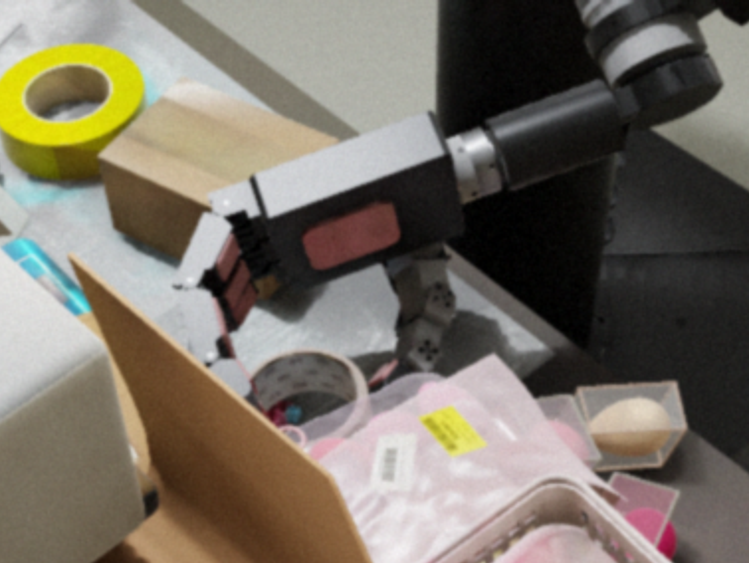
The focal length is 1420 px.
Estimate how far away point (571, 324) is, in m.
1.418
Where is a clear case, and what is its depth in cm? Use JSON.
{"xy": [625, 443], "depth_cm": 98.9}
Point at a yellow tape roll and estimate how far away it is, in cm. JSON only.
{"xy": [24, 98], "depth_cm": 125.1}
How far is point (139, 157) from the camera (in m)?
1.128
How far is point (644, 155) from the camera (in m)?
1.681
